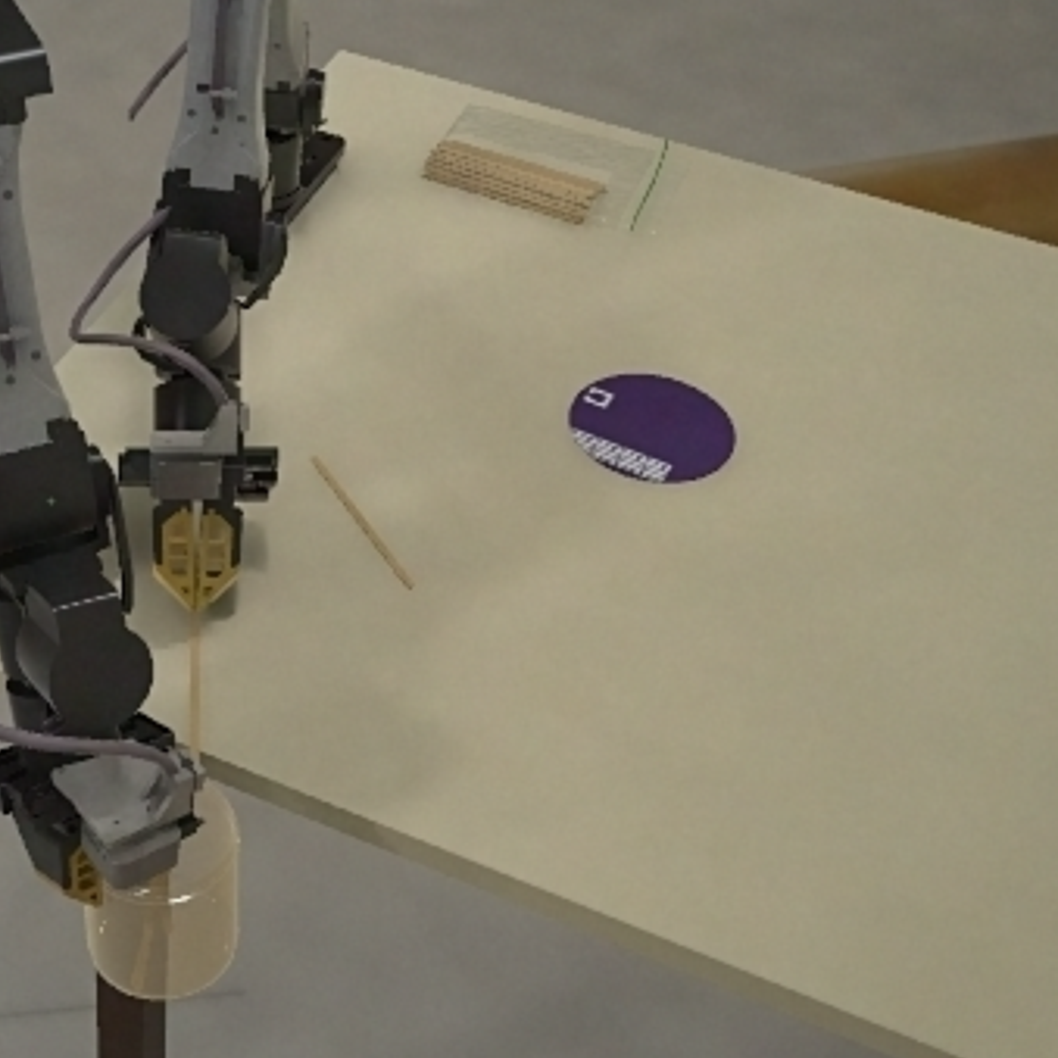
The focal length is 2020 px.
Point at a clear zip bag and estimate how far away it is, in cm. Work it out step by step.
Location: (494, 173)
Opposite edges: (437, 146), (676, 191)
Size in the image = √((676 - 437)² + (191 - 146)²) = 243 px
Actual size ≈ 20.1 cm
Distance = focal length · actual size / size in the image = 2020 · 20.1 / 243 = 167.1 cm
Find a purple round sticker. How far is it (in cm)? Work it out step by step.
Location: (678, 447)
Opposite edges: (571, 429), (732, 429)
Size in the image = 732 - 571 = 161 px
Actual size ≈ 11.7 cm
Distance = focal length · actual size / size in the image = 2020 · 11.7 / 161 = 146.8 cm
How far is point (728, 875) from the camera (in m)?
1.150
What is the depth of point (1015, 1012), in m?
1.089
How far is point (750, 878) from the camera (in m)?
1.149
